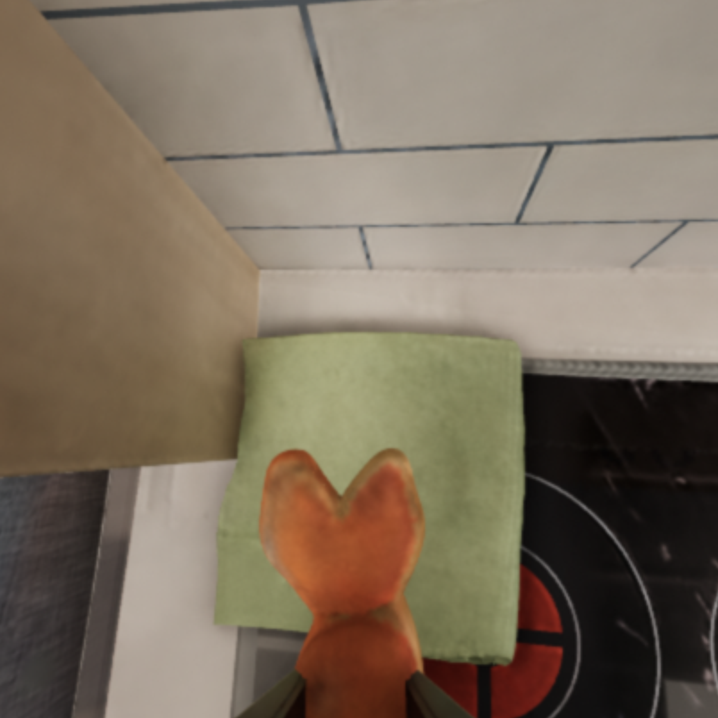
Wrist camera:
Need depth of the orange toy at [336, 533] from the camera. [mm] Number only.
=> 85
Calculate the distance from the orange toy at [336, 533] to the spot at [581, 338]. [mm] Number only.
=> 123
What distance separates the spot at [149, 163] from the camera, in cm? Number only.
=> 10.5
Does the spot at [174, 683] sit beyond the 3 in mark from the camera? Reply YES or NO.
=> YES
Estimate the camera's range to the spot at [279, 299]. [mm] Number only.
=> 181
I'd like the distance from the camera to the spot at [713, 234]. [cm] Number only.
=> 13.7
